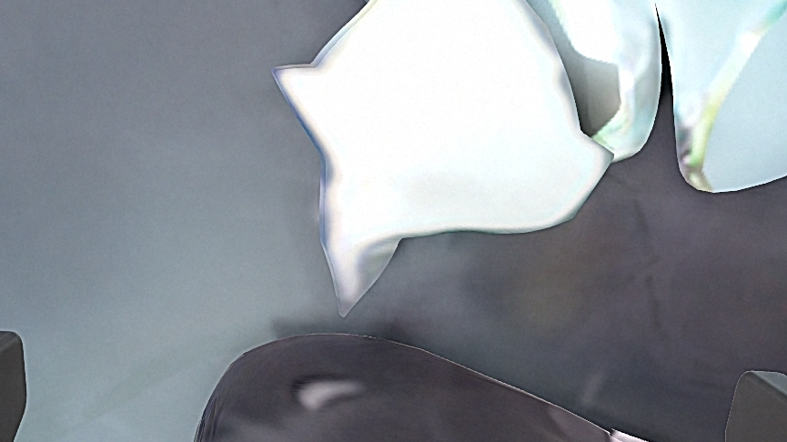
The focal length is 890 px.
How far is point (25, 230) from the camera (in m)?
0.26
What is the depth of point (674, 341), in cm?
21.5
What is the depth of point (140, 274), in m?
0.25
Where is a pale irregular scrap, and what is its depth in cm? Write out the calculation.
Position in the image: (442, 52)
Edges: (320, 160), (560, 56)
Size in pixels = sqrt((560 - 320)^2 + (160 - 56)^2) = 262 px
Real size: about 5.5 cm
Distance = focal length * real size / size in pixels = 890 * 5.5 / 262 = 18.7 cm
